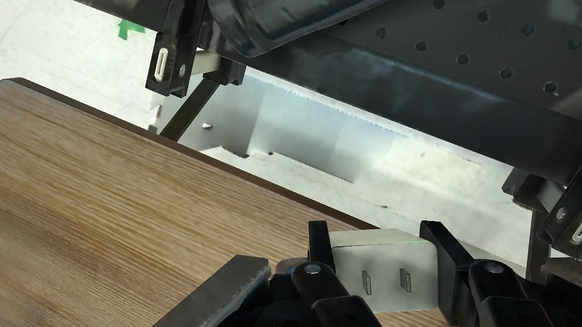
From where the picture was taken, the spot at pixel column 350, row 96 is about 29.0 centimeters away.
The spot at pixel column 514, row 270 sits 102.1 centimeters from the camera.
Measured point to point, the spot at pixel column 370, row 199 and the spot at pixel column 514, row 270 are 36.9 centimeters apart.
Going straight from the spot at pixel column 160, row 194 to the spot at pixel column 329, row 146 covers 72.1 centimeters.
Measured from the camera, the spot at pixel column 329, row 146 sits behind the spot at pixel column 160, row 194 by 68.9 centimeters.
